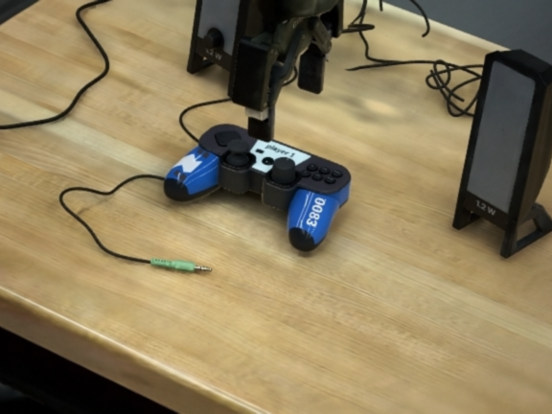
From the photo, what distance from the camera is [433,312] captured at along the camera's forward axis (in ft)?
6.45

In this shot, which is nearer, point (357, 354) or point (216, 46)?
point (357, 354)

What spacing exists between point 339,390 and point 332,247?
0.620 feet

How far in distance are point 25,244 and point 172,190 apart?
0.14 metres

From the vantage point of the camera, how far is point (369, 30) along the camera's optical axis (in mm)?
2331

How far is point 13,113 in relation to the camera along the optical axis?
2.18 metres

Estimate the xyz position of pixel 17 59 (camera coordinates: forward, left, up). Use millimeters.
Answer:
(2256, 241, 137)

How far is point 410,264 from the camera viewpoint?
2020 millimetres

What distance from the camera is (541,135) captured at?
6.524 ft

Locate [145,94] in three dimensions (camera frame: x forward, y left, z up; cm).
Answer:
(221.8, 12.0, 10.3)

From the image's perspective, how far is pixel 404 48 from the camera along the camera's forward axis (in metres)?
2.31

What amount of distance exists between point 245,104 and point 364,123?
265 millimetres

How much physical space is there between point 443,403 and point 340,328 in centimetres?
11.9

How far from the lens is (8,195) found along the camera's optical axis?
81.69 inches

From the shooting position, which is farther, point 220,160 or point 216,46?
point 216,46

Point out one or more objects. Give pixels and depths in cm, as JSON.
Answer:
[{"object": "gamepad", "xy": [190, 179], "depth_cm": 206.3}, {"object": "aux jack", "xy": [186, 266], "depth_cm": 199.1}]

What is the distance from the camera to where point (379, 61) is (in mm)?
2281

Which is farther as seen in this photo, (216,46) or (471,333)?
(216,46)
